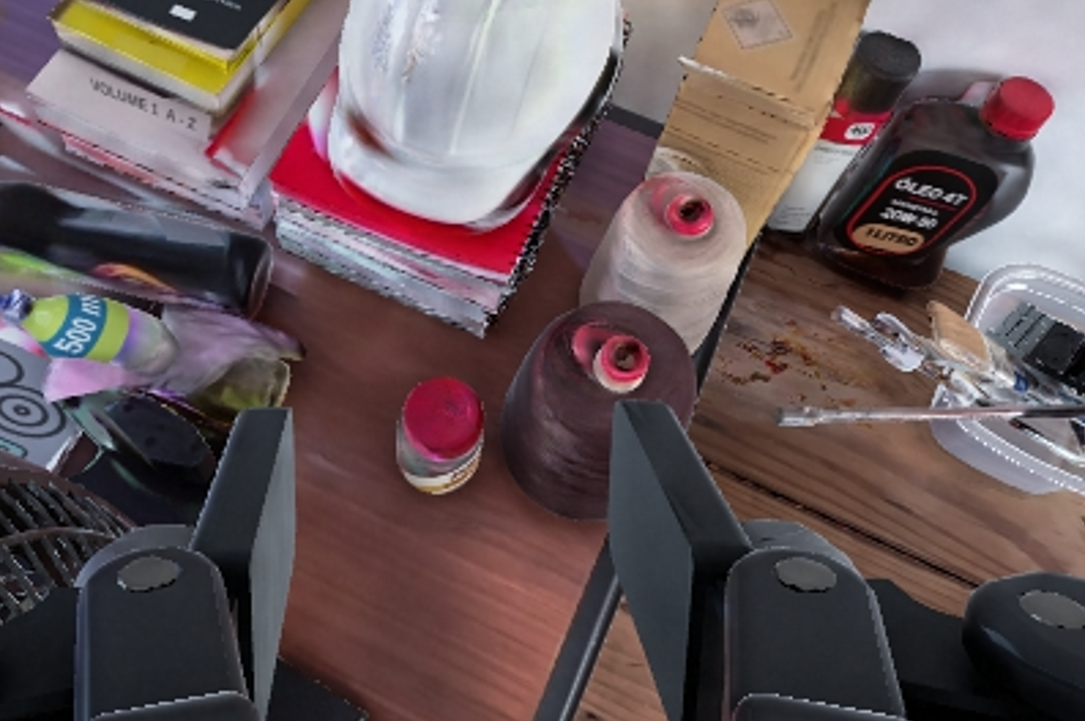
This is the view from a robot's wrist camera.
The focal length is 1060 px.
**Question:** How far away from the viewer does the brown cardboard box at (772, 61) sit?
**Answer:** 0.760 meters

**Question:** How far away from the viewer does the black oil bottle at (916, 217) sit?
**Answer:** 0.910 meters

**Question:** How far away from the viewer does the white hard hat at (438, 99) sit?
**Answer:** 0.706 meters

